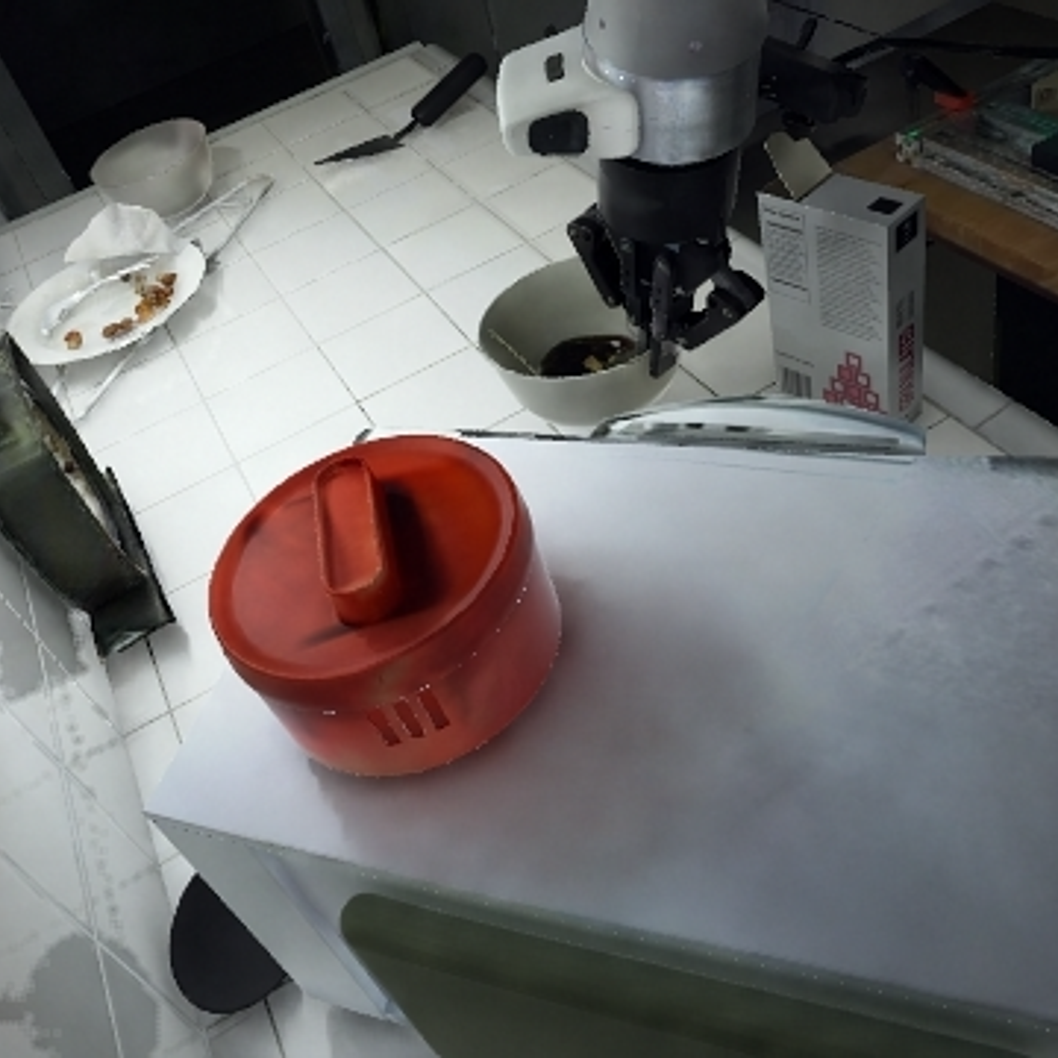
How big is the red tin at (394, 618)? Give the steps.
Actual size ≈ 12.3 cm
Edge pixels: (316, 461), (463, 754)
Size in the image = √((463 − 316)² + (754 − 461)²) = 328 px
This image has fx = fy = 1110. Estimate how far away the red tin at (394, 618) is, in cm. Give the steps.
Distance = focal length × actual size ÷ size in the image = 1110 × 12.3 ÷ 328 = 41.6 cm
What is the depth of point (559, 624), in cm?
43.2
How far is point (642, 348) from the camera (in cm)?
69.8
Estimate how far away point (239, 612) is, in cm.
40.3
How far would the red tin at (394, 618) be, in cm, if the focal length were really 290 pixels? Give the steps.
Distance = focal length × actual size ÷ size in the image = 290 × 12.3 ÷ 328 = 10.9 cm
